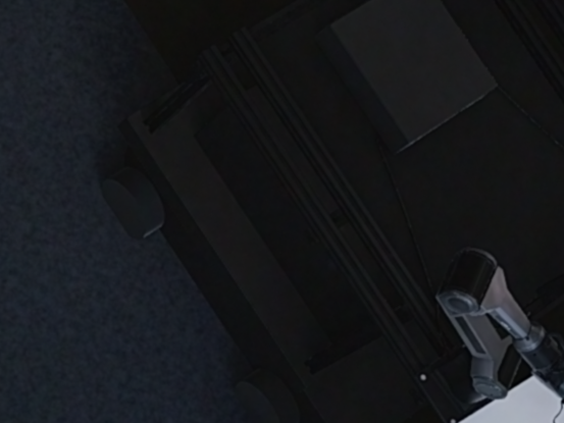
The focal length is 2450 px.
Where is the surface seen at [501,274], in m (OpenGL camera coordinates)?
(0.357, -0.103, -4.007)

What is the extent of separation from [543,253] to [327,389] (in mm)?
594

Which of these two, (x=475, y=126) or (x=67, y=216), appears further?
(x=67, y=216)

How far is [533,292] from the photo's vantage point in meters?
4.501

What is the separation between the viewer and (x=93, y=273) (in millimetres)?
4950

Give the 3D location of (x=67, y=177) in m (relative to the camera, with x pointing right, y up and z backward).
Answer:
(-0.436, 0.069, -4.988)

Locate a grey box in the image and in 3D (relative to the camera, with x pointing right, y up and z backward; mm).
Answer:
(423,89), at (257, 222, -4450)

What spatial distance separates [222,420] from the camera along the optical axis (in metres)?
4.970

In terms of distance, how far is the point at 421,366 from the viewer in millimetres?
4346

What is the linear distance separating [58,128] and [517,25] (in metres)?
0.989

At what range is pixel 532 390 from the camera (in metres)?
4.422

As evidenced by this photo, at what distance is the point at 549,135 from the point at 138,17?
1.005 metres

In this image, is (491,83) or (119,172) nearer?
(491,83)

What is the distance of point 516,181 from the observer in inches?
179.28

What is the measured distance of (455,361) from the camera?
4.262 m

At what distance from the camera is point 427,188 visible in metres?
4.476

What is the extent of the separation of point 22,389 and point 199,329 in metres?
0.403

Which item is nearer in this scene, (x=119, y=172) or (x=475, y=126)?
(x=475, y=126)
